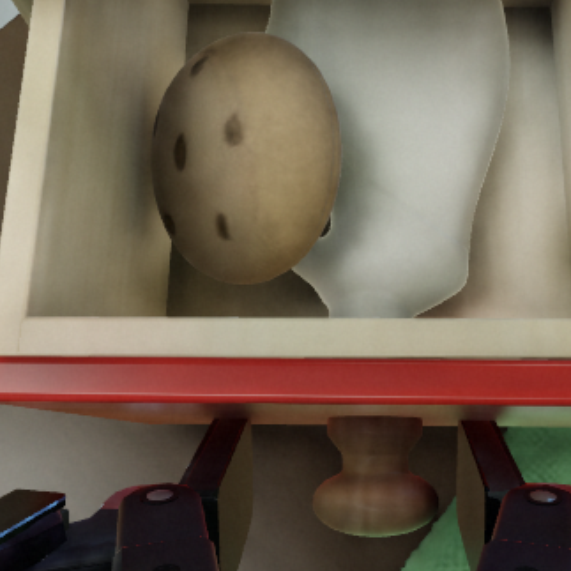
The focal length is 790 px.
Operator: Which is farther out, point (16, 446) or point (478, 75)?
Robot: point (16, 446)
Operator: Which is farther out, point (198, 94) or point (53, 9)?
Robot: point (198, 94)
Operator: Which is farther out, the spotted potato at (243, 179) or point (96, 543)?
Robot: the spotted potato at (243, 179)
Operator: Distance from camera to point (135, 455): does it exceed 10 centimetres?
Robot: yes
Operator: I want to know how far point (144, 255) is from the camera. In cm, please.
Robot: 18 centimetres
